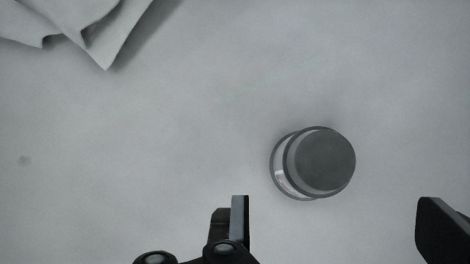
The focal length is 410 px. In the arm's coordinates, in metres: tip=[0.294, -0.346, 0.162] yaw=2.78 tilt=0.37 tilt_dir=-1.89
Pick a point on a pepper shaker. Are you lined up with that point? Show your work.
Pepper shaker: at (316, 173)
Where the gripper would land: (296, 201)
Gap right in the picture ≈ 0.000 m
Gap up in the picture ≈ 0.016 m
Picture right, in the arm's axes = (cos(yaw), sin(yaw)) = (cos(2.78), sin(2.78)) = (-0.935, 0.354)
Picture up, in the arm's axes = (-sin(yaw), cos(yaw)) = (-0.354, -0.935)
Move = gap right × picture right + gap up × picture up = 0.000 × (-0.935, 0.354) + 0.016 × (-0.354, -0.935) = (-0.006, -0.015) m
Target = tip + move = (0.294, -0.346) + (-0.006, -0.015) = (0.288, -0.361) m
Length of the move = √((-0.006)² + (-0.015)²) = 0.016 m
Lined up (within 0.02 m)? 0.016 < 0.02, so yes
